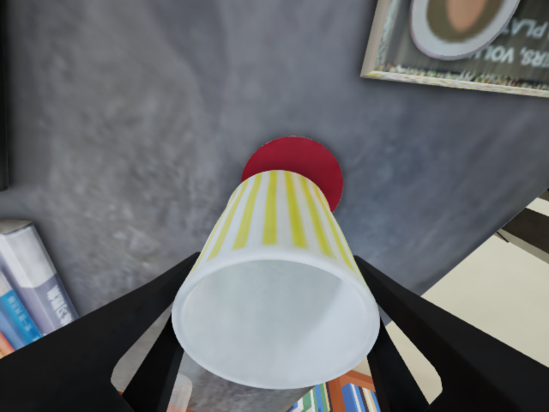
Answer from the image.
(1) By what amount is the yellow striped white mug seen at (246, 283) deeper than point (184, 286)? [m] Return JSON.
Solution: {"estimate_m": 0.069}
(2) Need depth of point (268, 144) from the camera. [m] Return JSON.
Solution: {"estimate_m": 0.162}
(3) What is the Euclidean distance between the yellow striped white mug seen at (246, 283) and point (346, 276)? [m] Return JSON.
Solution: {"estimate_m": 0.089}
(4) Can you tell if point (302, 212) is more than 0.13m away from the camera? Return JSON.
Solution: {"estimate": false}
(5) depth from camera for point (327, 227)
[m] Return JSON.
Solution: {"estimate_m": 0.090}
(6) Estimate the camera's range to point (256, 249). [m] Return JSON.
Solution: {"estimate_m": 0.065}
